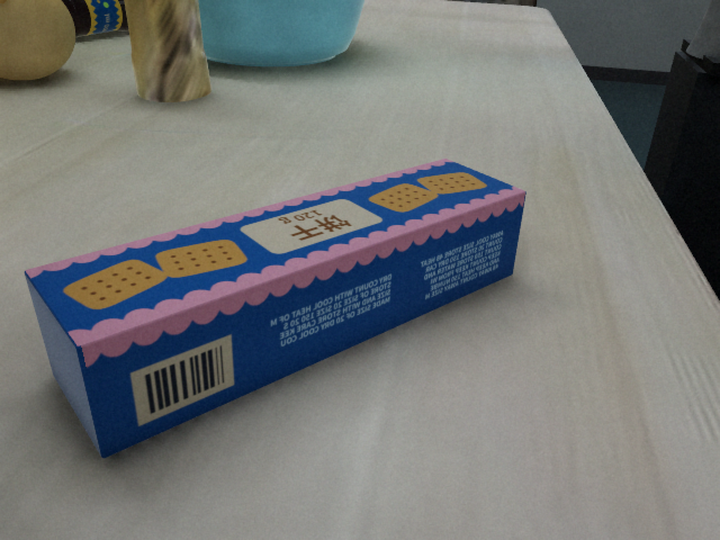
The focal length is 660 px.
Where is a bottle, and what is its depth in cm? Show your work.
Pixel: (176, 73)
Edge pixels: (130, 54), (203, 43)
Size in the image = sqrt((203 - 130)^2 + (54 - 43)^2) = 74 px
Actual size: about 6.4 cm
Depth = focal length * actual size / size in the image = 660 * 6.4 / 74 = 57.1 cm
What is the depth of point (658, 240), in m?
0.378
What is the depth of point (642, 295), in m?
0.323
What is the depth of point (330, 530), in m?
0.195
